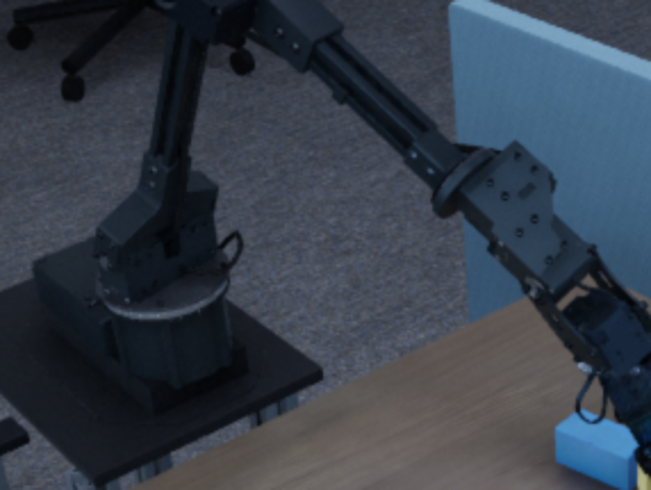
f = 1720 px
<question>How long would a straight line from pixel (51, 409) to pixel (331, 78) be? Answer in m. Number only.</question>
<answer>0.41</answer>
<question>How do pixel (331, 78) and pixel (142, 210) compare, which is closer to the camera?</question>
<answer>pixel (331, 78)</answer>
<question>depth of pixel (586, 203)
Answer in m. Number only.</question>
<answer>1.72</answer>
<question>Tell me if pixel (174, 436) is farther away than pixel (33, 450).</question>
<answer>No.</answer>
<question>From where this photo was taken, how far away is pixel (233, 297)? Answer in m. Number only.</question>
<answer>2.90</answer>
<question>From this vantage point, how far off is pixel (51, 409)? Answer in m. Number only.</question>
<answer>1.30</answer>
